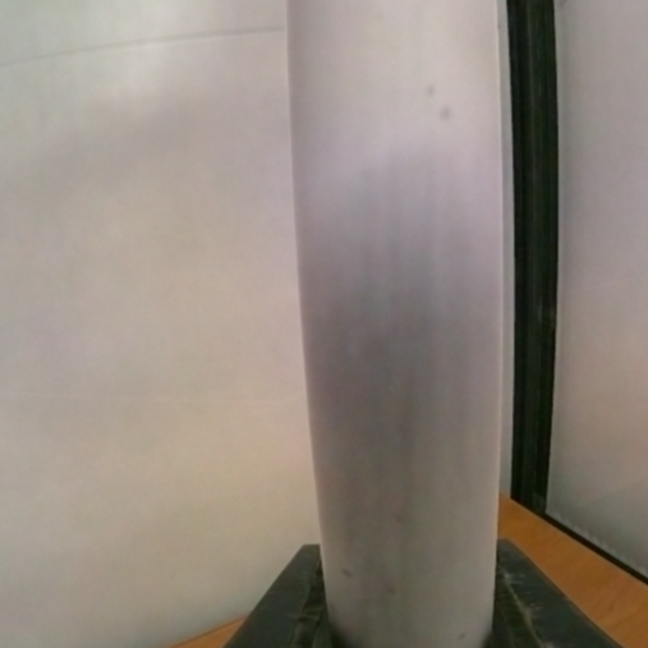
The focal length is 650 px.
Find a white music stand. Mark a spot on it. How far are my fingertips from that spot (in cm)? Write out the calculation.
Where the fingertips would meet: pixel (406, 589), depth ~ 9.4 cm
White music stand: pixel (412, 502), depth ~ 5.5 cm
Ahead = object depth - fingertip depth = 5.5 - 9.4 = -3.9 cm
Right of the fingertips ~ 0.0 cm
Down from the fingertips ~ -2.5 cm
Total distance = sqrt(ahead**2 + right**2 + down**2) = sqrt((-3.9)**2 + 0.0**2 + (-2.5)**2) = 4.6 cm
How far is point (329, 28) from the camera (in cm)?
4.6
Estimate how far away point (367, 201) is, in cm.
4.9
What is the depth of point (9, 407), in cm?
37.3
